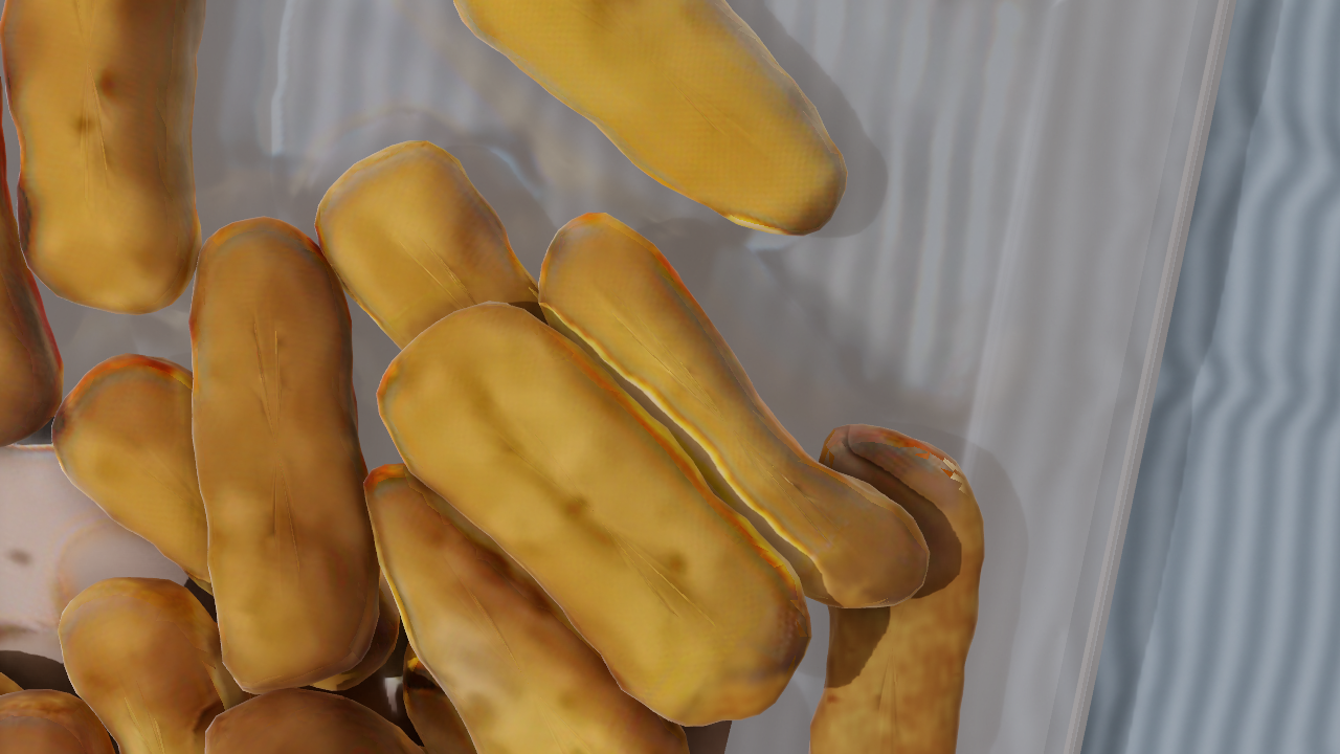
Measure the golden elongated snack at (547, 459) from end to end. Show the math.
Real size ≈ 12.0 cm
Edges: (423, 331), (778, 697)
Size in pixels = √((778 − 423)² + (697 − 331)²) = 510 px
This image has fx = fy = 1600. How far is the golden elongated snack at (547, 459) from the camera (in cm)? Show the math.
Depth = focal length × real size / size in pixels = 1600 × 12.0 / 510 = 37.6 cm
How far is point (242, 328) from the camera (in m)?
0.386
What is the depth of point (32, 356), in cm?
39.5
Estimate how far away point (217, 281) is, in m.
0.390
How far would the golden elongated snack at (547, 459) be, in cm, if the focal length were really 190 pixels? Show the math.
Depth = focal length × real size / size in pixels = 190 × 12.0 / 510 = 4.5 cm
